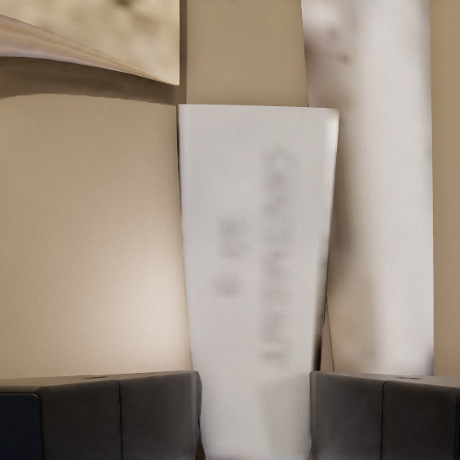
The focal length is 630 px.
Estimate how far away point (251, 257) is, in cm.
13.4
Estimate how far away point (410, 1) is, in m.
0.153
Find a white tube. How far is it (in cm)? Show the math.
Position in the image: (265, 159)
Opposite edges: (183, 282), (327, 282)
Size in pixels = 327 − 183 = 144 px
True size ≈ 3.0 cm
Depth = focal length × true size / size in pixels = 630 × 3.0 / 144 = 13.1 cm
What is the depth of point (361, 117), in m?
0.145
